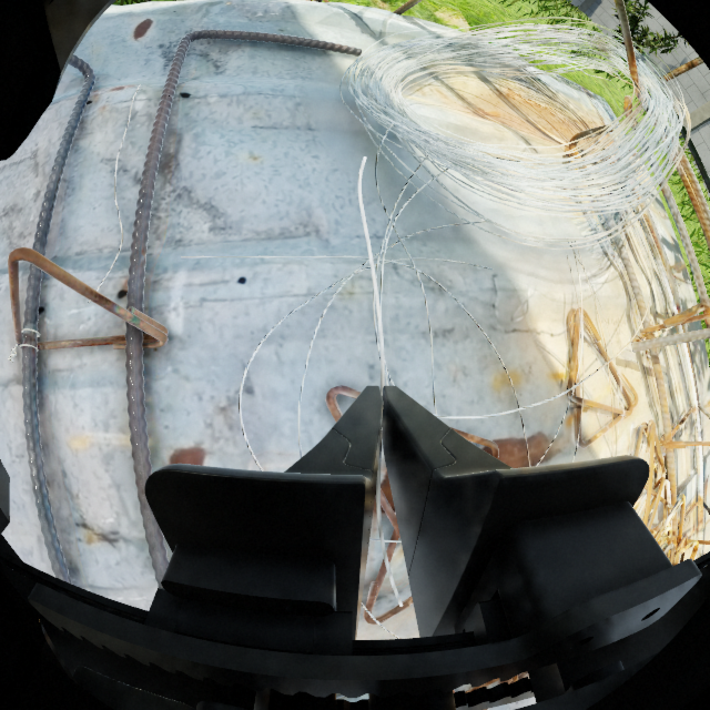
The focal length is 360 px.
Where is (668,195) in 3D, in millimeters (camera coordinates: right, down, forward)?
(325, -165, 245)

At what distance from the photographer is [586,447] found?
295mm

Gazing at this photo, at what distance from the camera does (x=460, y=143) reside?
22.9 centimetres

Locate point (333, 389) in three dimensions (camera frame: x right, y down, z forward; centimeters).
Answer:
(-1.4, 2.3, 23.9)

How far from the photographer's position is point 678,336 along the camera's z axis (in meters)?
0.258

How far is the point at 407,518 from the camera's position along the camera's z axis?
7.8 centimetres

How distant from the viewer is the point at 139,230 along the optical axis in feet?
0.630

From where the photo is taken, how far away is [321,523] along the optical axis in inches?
1.59

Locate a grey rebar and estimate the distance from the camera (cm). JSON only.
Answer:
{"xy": [30, 388], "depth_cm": 15.8}

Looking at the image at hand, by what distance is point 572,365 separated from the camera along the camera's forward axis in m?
0.291

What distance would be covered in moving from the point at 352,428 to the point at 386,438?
0.024 m

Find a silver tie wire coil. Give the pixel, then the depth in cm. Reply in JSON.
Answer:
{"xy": [417, 131], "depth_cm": 24.1}

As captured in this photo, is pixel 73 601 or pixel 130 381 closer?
pixel 73 601

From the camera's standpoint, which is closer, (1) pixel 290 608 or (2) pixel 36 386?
(1) pixel 290 608

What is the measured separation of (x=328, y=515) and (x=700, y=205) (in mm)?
454

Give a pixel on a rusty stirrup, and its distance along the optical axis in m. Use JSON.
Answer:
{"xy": [151, 337], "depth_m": 0.196}

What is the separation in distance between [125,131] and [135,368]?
202 mm

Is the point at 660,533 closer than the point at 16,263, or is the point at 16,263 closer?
the point at 16,263

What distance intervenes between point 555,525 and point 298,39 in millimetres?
442

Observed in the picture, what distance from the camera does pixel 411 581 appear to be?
0.074 m
